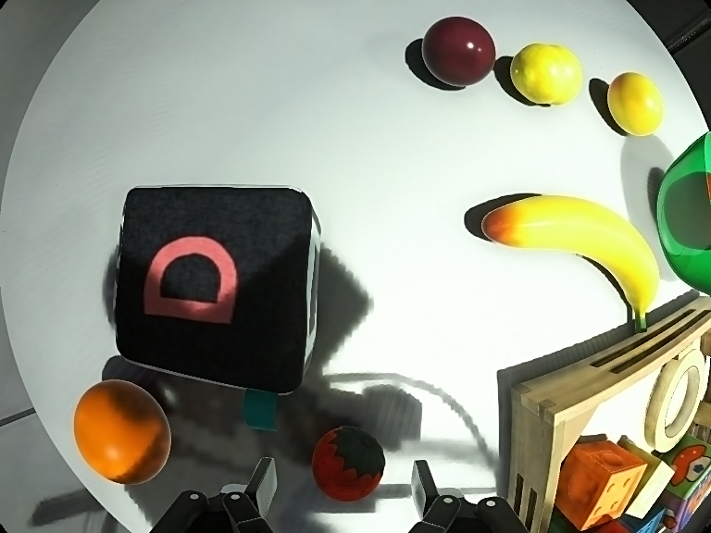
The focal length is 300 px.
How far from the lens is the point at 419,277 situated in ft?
0.584

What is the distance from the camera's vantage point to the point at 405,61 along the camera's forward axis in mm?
185

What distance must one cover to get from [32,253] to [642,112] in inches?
22.24

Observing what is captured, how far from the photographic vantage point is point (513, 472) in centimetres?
16.5

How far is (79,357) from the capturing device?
17.1cm

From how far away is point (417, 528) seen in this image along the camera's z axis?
0.079 metres

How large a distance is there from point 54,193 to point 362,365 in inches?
12.40

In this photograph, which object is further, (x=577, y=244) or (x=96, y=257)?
(x=96, y=257)

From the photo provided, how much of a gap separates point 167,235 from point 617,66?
432 millimetres

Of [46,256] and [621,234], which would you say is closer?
[621,234]

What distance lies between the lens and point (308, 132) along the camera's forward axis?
181 mm

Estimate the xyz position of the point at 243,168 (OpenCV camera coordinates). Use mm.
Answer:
(-73, -63, 180)

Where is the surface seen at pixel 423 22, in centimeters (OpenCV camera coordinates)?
(5.6, -20.1, 18.8)

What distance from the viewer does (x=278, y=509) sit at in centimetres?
16.9

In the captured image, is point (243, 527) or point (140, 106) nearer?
point (243, 527)

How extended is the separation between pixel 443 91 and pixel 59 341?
379mm

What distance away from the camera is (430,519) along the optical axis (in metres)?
0.087
